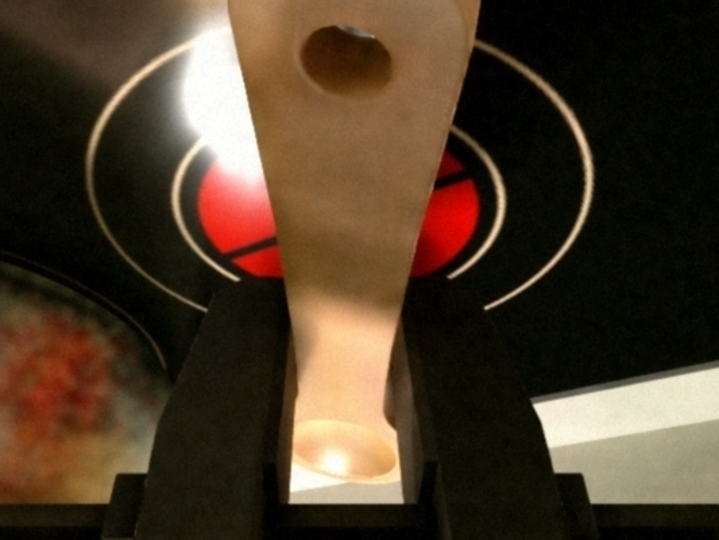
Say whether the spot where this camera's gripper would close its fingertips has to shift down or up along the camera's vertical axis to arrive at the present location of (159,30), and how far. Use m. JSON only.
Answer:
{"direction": "up", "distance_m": 0.041}

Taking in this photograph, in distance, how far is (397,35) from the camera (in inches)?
2.25

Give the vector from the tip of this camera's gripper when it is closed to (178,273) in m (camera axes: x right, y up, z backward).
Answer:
(-0.035, 0.007, -0.026)

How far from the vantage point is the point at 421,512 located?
9.6 centimetres

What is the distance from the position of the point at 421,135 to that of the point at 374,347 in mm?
48

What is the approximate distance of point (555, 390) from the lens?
0.199 m

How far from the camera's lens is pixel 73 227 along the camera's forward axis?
0.461ft

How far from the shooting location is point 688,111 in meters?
0.116

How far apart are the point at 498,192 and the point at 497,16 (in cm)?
3.7

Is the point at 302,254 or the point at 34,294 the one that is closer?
the point at 302,254

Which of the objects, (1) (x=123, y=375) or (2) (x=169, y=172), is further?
(1) (x=123, y=375)

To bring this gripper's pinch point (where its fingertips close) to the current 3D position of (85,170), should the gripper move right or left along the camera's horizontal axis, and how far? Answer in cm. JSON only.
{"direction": "left", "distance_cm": 4.5}

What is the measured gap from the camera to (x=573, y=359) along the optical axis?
184 millimetres

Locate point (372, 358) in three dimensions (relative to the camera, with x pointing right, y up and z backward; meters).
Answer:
(0.002, -0.013, -0.112)

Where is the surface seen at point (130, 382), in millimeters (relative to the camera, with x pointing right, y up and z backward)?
(-48, -23, -154)

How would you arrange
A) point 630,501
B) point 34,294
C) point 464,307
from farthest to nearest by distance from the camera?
point 630,501 > point 34,294 > point 464,307

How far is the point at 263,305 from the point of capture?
0.367 feet

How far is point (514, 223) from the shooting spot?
0.139 m

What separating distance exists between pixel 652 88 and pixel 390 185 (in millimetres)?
59

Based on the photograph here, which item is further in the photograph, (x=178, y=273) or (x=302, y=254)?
(x=178, y=273)

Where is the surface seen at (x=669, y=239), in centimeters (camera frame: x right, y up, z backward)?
(5.9, 0.6, -14.3)

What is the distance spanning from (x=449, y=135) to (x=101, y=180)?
0.198ft

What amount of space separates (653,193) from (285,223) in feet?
0.254

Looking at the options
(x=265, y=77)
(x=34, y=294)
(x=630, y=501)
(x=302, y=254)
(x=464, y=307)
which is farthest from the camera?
(x=630, y=501)

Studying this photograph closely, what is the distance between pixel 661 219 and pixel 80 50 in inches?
4.06

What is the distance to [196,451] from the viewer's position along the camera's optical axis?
3.60 inches

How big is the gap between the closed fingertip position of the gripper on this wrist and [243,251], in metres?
0.031
